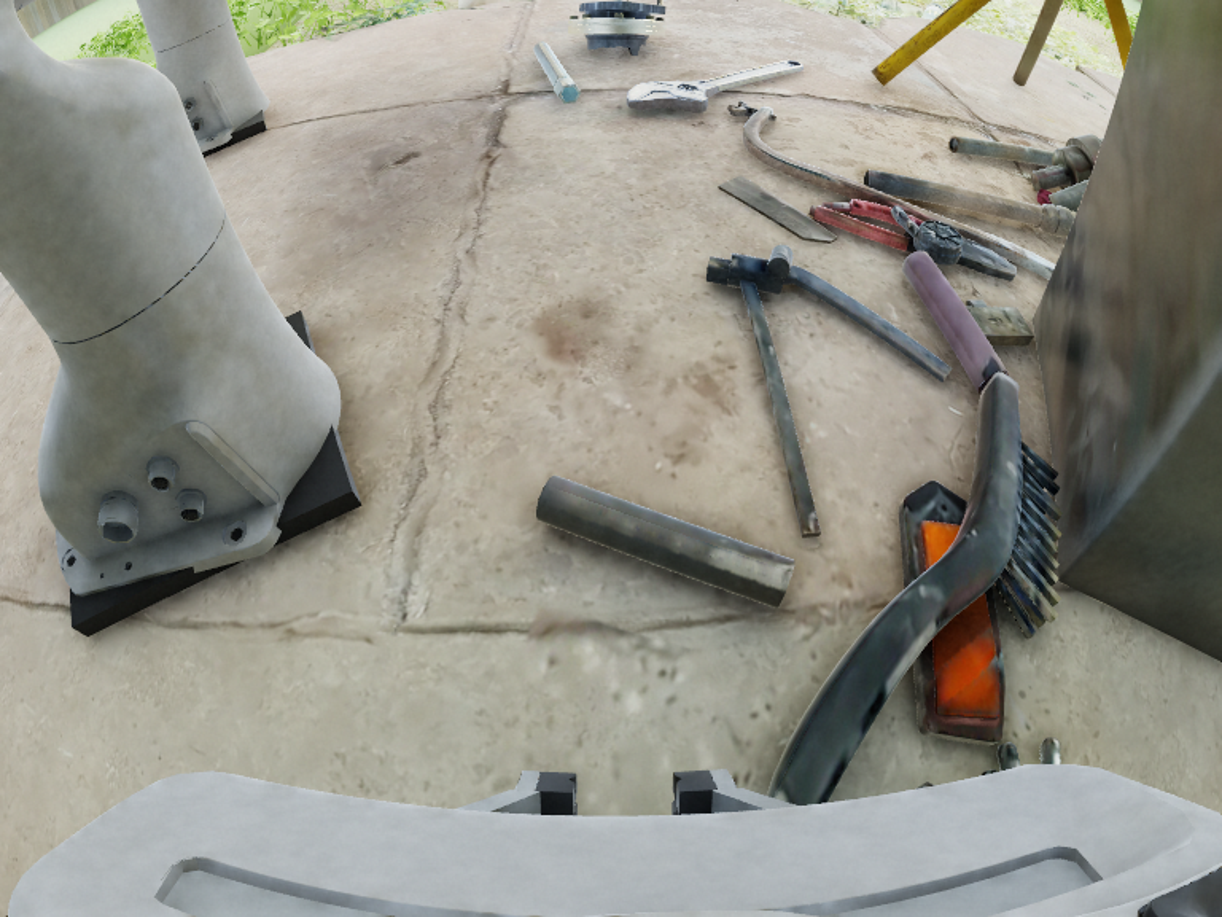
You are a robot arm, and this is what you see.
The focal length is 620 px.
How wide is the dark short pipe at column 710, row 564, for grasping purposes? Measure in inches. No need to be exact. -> 1
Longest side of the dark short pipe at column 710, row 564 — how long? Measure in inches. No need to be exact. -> 5
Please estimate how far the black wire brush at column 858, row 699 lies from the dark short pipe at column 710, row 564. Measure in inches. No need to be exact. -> 4
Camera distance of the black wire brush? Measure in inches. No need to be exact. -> 9
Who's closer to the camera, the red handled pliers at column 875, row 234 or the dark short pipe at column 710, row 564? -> dark short pipe
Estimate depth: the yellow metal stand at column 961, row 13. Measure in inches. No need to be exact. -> 22
